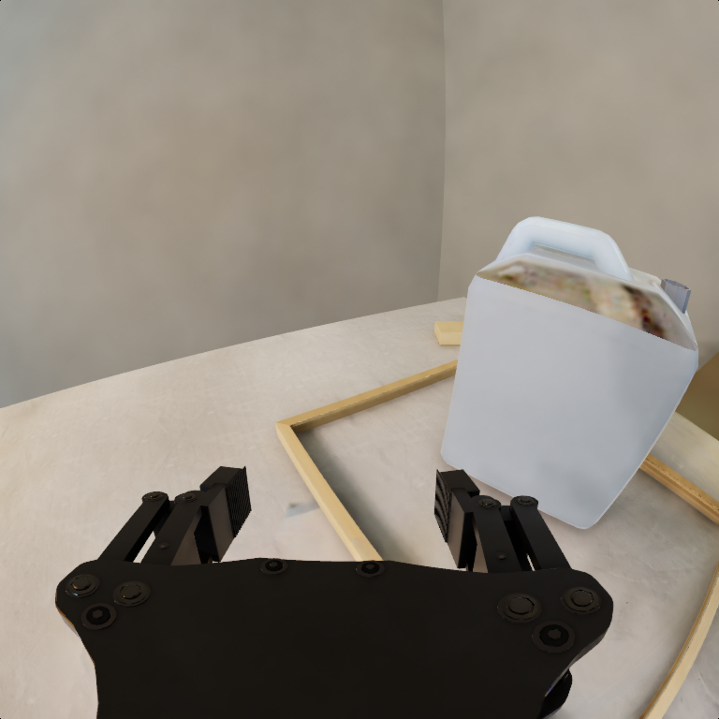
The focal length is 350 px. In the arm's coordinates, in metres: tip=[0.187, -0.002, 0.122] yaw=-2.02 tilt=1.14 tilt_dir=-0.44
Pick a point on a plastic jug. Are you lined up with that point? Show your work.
Plastic jug: pixel (545, 349)
Where the gripper would land if lowered vertically: (352, 630)
Offset right in the image ≈ 0.126 m
Offset up in the image ≈ 0.107 m
Image right, in the arm's axes = (cos(yaw), sin(yaw)) = (cos(-2.02), sin(-2.02)) = (-0.434, -0.901)
Image up, in the arm's axes = (-sin(yaw), cos(yaw)) = (0.901, -0.434)
Move = offset right × image right + offset up × image up = 0.126 × (-0.434, -0.901) + 0.107 × (0.901, -0.434) = (0.042, -0.160) m
Goal = tip + move = (0.187, -0.002) + (0.042, -0.160) = (0.229, -0.162) m
Distance to move = √(0.042² + (-0.160)²) = 0.165 m
Lined up (within 0.02 m)? 0.165 ≥ 0.02, so no
